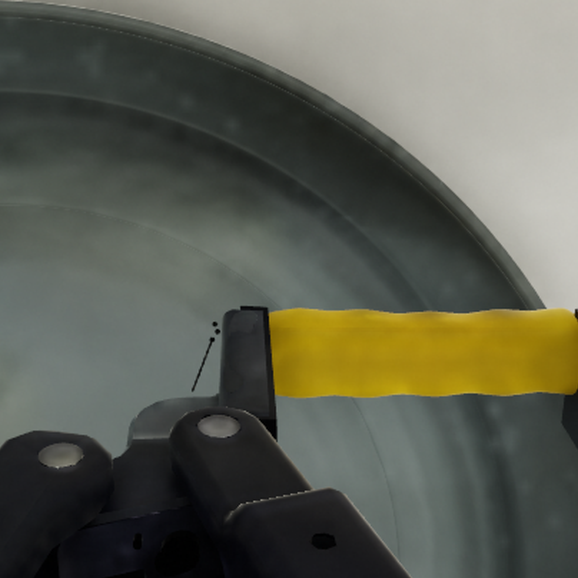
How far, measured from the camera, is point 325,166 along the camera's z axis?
0.20 m

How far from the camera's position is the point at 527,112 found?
23.1 centimetres

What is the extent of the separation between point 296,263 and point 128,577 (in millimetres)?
117

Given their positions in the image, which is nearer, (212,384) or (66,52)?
(66,52)

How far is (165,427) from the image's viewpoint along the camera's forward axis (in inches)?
5.34

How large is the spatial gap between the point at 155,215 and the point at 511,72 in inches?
3.28

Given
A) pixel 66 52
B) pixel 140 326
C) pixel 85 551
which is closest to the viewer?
pixel 85 551

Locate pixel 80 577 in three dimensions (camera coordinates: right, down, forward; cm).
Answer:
(-2.3, 3.2, 11.8)

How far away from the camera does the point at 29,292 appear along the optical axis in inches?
8.67

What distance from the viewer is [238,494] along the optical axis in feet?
0.36

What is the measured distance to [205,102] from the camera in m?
0.20

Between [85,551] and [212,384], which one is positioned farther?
[212,384]

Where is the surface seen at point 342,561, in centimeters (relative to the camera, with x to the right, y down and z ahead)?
(0.5, 2.4, 9.5)

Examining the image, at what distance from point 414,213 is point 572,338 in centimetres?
4.8

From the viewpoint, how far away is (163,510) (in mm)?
120

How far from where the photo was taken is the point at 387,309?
0.749 feet

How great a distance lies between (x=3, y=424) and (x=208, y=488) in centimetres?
12.4
